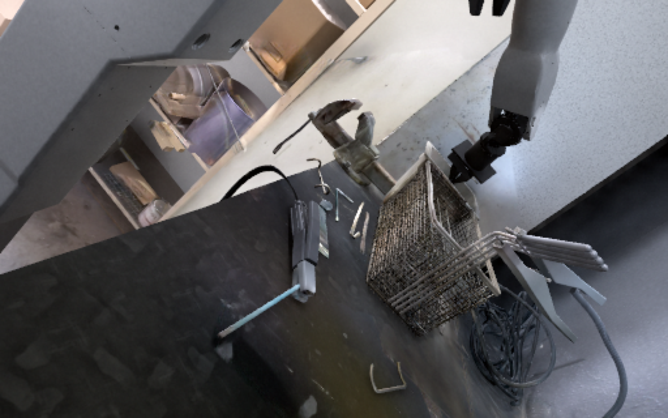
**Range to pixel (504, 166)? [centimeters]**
Maybe 118.9 cm.

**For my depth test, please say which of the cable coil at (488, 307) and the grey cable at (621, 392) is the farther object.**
It would be the cable coil.

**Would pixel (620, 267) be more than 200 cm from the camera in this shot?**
no

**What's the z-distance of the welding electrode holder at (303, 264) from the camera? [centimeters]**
60.0 cm or so.

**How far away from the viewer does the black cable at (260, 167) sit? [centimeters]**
About 78.3 cm from the camera.

